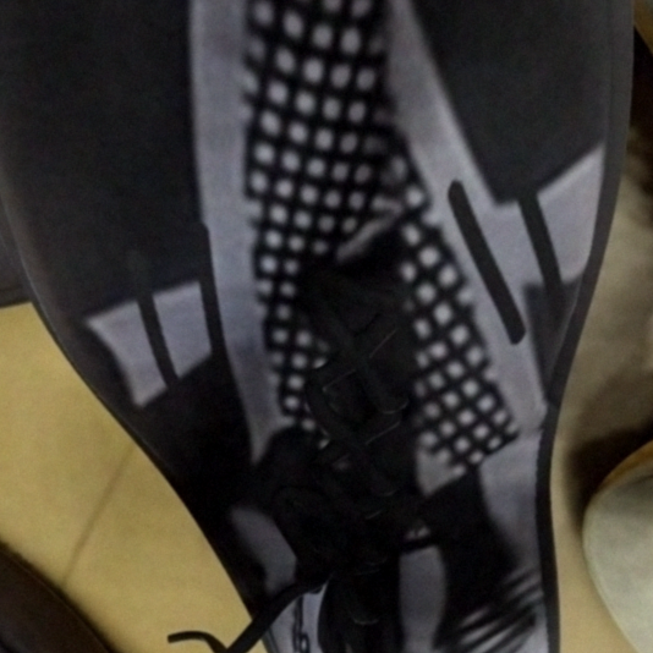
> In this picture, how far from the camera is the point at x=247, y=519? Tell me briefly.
From the lens, the point at x=247, y=519 is about 13.8 cm away.
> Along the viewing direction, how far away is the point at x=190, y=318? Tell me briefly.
The z-distance from the camera to the point at x=190, y=318 is 12.1 cm.
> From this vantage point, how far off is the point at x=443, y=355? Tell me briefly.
The point at x=443, y=355 is at a depth of 11.5 cm.
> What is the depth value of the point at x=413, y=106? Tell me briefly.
Along the camera's viewing axis, the point at x=413, y=106 is 9.6 cm out.
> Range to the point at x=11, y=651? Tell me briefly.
The depth of the point at x=11, y=651 is 21.2 cm.
